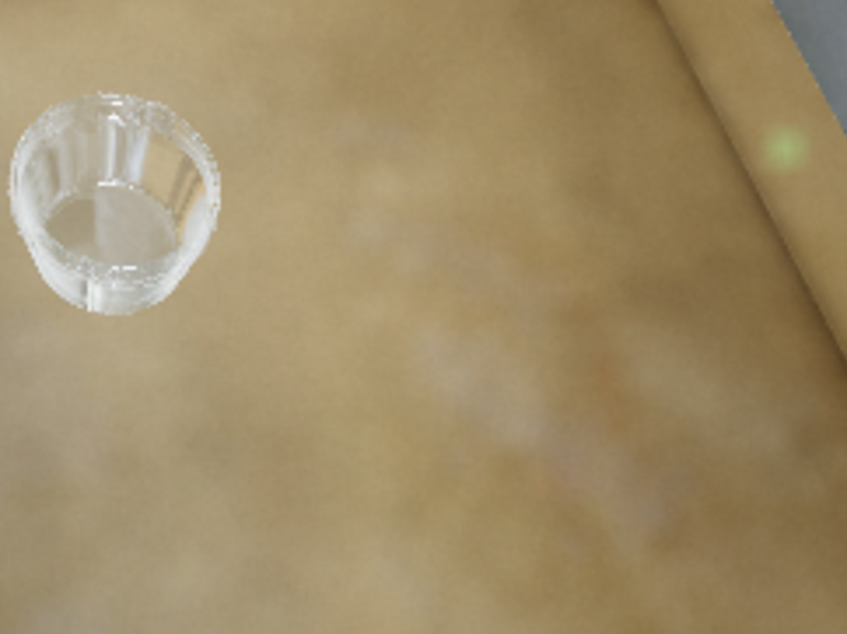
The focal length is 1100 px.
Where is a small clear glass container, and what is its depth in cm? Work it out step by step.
Location: (131, 197)
Endpoints: (115, 95), (115, 314)
Size in pixels = 314 - 95 = 219 px
Real size: about 9.3 cm
Depth = focal length * real size / size in pixels = 1100 * 9.3 / 219 = 46.7 cm
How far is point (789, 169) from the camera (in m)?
0.613
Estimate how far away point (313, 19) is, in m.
0.585
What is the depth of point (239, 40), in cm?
56.6
